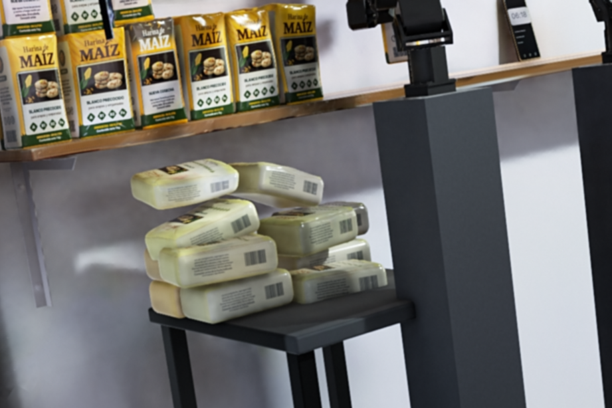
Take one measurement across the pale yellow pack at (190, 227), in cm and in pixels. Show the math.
True size ≈ 20.4 cm
Opposite edges: (145, 240), (255, 209)
Size in pixels = √((255 - 145)² + (240 - 209)²) = 114 px
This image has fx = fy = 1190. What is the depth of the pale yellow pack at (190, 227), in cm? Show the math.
Distance from the camera = focal length × true size / size in pixels = 1190 × 20.4 / 114 = 212.9 cm
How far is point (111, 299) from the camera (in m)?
2.38
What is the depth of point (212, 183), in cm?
213.2
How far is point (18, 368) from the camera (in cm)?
228.7
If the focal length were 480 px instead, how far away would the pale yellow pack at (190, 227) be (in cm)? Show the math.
Distance from the camera = focal length × true size / size in pixels = 480 × 20.4 / 114 = 85.9 cm
